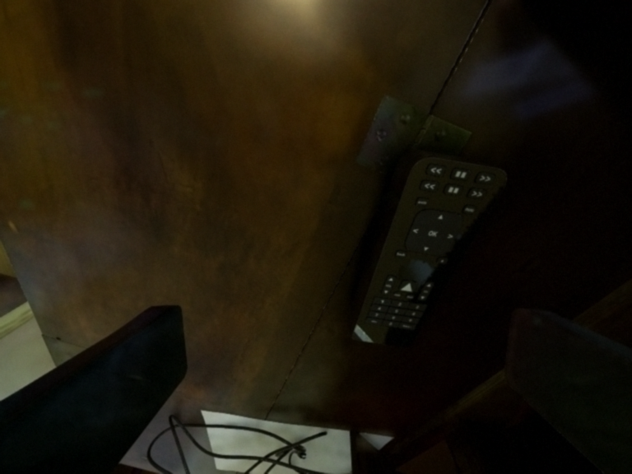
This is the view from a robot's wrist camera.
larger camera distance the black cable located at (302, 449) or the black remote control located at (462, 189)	The black cable
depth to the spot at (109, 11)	12.4 cm
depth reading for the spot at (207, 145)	15.4 cm
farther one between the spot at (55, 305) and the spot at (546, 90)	The spot at (55, 305)
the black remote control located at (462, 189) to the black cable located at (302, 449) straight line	41.9 cm
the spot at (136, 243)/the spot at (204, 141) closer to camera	The spot at (204, 141)
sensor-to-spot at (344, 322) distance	22.6 cm
